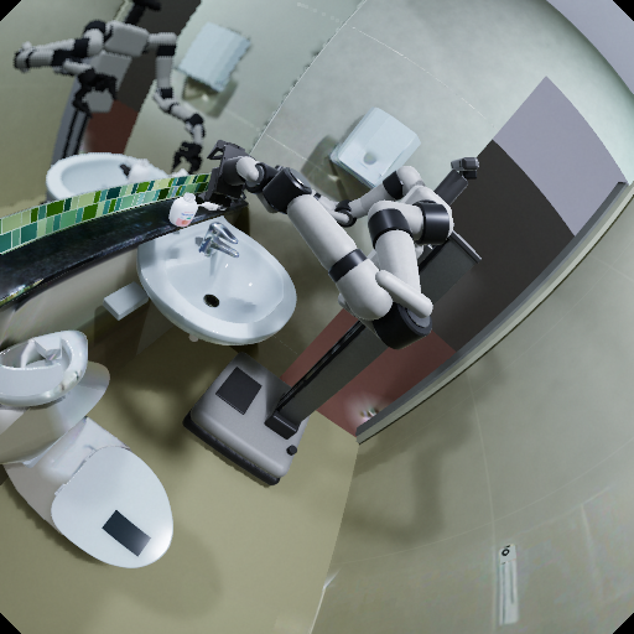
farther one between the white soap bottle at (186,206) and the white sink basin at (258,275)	the white sink basin
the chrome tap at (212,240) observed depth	908 millimetres
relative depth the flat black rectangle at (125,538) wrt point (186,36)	75 millimetres
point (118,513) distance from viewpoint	508 millimetres
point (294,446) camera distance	1178 millimetres
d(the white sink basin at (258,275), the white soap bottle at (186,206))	446 millimetres
